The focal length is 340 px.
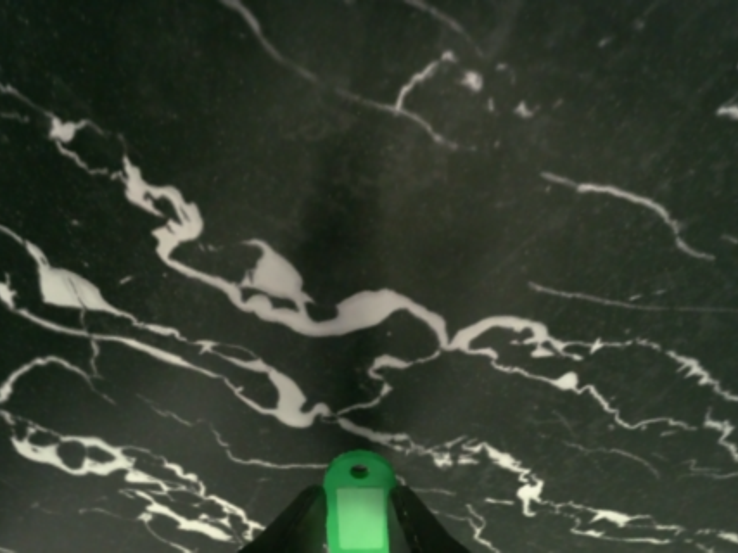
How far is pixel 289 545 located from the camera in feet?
0.211

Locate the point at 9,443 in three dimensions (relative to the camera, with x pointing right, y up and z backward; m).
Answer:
(-0.137, -0.064, -0.130)

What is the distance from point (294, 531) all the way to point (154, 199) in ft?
0.277

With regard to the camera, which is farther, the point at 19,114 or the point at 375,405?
the point at 375,405

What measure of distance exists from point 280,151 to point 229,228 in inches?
1.00

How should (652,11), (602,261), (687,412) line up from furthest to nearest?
(687,412) > (602,261) > (652,11)

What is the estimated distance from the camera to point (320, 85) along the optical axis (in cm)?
7.6

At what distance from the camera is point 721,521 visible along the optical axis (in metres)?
0.135

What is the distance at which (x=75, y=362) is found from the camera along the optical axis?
11.2 cm

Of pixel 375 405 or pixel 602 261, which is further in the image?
pixel 375 405

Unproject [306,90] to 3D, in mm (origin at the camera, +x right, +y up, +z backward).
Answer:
(-14, 42, -76)

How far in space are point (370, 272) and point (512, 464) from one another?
0.310 feet

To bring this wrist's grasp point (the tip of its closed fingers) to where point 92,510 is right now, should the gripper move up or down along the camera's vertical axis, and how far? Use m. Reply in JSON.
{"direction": "down", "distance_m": 0.042}

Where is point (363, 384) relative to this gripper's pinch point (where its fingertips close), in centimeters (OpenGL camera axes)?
(0.1, 2.3, -1.3)

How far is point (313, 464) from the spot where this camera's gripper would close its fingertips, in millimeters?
38

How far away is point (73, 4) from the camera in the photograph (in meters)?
0.071

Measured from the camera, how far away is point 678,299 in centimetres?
9.4

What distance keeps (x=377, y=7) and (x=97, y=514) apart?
0.214 m

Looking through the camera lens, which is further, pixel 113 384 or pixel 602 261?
pixel 113 384

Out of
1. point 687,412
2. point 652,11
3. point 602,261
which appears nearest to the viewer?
point 652,11

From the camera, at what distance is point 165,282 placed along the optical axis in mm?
98

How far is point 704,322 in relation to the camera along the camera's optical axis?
97mm

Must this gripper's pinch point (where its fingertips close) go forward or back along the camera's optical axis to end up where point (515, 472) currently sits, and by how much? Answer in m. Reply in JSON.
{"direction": "forward", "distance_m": 0.028}

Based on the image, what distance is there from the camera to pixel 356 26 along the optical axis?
0.232ft

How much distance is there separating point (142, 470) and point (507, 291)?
0.153 meters

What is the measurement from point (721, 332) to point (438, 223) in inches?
3.63

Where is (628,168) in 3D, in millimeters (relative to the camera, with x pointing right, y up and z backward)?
(63, 26, -80)
